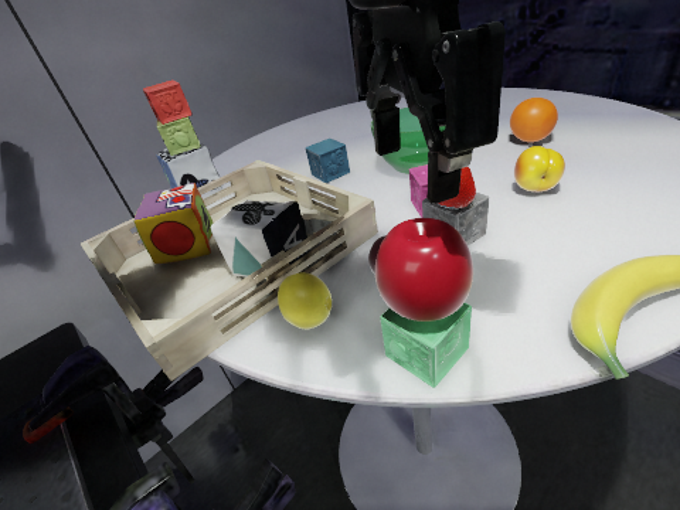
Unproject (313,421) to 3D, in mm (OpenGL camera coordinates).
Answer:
(-103, -650, -1432)

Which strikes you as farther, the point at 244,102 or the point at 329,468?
the point at 329,468

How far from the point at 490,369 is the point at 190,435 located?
1.505m

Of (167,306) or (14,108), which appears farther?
(14,108)

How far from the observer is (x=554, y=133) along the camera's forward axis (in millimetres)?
653

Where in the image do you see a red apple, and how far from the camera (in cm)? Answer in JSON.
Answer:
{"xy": [415, 272], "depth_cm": 25.6}

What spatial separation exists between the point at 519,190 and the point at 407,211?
0.531ft

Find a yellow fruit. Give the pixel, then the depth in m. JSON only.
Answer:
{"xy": [529, 177], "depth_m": 0.487}

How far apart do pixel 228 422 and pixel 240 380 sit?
0.598 ft

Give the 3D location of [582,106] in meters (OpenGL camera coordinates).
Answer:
(0.480, 0.293, -0.728)

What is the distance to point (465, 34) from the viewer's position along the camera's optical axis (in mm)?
172

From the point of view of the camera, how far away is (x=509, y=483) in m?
1.151

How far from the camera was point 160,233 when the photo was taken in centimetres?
48.6

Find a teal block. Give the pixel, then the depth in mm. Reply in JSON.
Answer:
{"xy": [325, 155], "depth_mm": 626}

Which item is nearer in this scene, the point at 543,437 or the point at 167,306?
the point at 167,306

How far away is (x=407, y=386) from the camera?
31.3cm

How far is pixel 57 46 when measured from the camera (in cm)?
84.5

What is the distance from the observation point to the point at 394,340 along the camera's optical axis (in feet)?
1.036

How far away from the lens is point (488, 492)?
114.2 centimetres

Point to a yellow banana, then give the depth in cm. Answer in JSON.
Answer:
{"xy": [660, 274], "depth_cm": 32.1}

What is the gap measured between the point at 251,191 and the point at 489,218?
1.313ft
